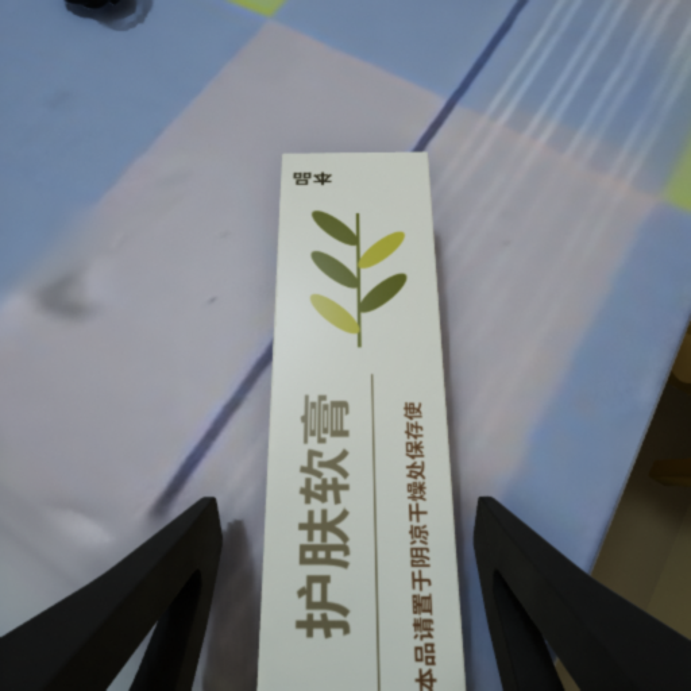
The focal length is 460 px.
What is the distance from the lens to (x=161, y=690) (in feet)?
0.267

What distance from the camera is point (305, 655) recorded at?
8.3 centimetres

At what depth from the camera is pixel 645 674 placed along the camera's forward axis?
0.050m

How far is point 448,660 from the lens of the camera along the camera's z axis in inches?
3.25

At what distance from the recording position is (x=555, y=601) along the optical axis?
2.60 inches

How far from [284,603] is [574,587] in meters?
0.050

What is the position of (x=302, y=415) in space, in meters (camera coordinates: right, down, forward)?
(-0.009, 0.014, 0.097)

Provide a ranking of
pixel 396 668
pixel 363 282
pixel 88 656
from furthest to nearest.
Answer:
pixel 363 282 > pixel 396 668 > pixel 88 656

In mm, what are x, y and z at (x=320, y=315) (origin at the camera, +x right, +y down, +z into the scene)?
(-6, -7, 103)

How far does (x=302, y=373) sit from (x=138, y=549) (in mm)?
44

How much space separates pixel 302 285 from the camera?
0.347 feet

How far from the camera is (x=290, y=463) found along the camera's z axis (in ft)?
0.307

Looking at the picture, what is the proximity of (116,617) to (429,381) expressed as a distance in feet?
0.220

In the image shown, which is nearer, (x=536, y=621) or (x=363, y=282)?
(x=536, y=621)

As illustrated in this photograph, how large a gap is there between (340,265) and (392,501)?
0.053 m

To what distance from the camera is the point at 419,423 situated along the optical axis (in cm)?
9.6

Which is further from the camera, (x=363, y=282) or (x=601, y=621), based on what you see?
(x=363, y=282)

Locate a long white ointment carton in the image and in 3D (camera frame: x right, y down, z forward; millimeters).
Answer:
[373, 352], at (6, 2, 100)
